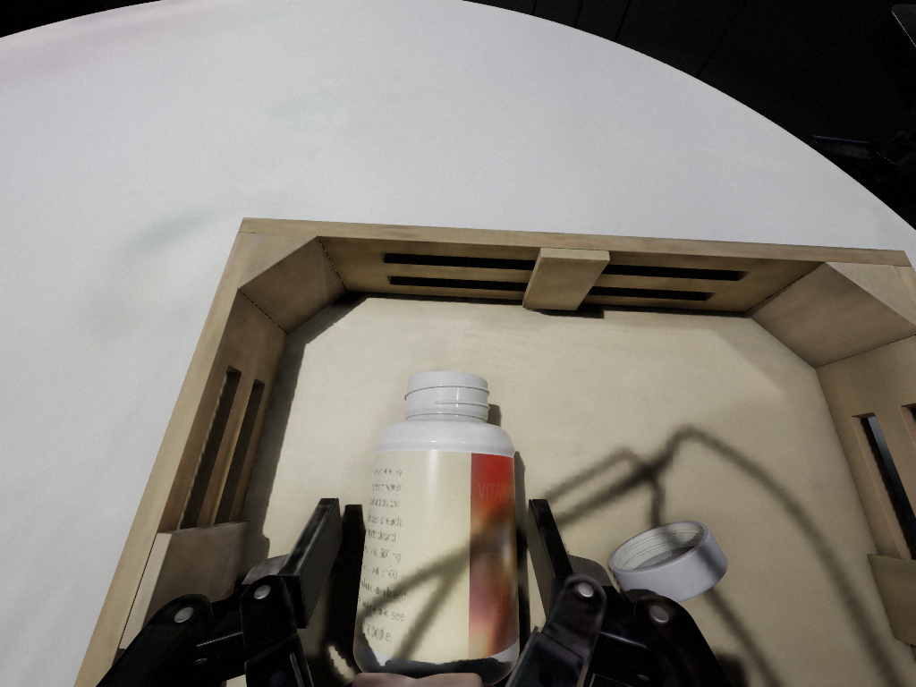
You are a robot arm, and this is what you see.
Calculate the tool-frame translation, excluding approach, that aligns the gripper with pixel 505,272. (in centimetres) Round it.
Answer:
Right by 3 centimeters / up by 10 centimeters
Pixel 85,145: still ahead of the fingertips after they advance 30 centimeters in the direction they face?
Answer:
No
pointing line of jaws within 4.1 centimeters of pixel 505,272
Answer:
No
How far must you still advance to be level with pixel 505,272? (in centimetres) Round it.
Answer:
Approximately 5 centimeters
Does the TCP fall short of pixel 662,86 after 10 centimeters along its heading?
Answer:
Yes
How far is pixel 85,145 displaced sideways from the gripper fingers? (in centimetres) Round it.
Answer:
Left by 25 centimeters
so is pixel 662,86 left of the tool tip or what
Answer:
No
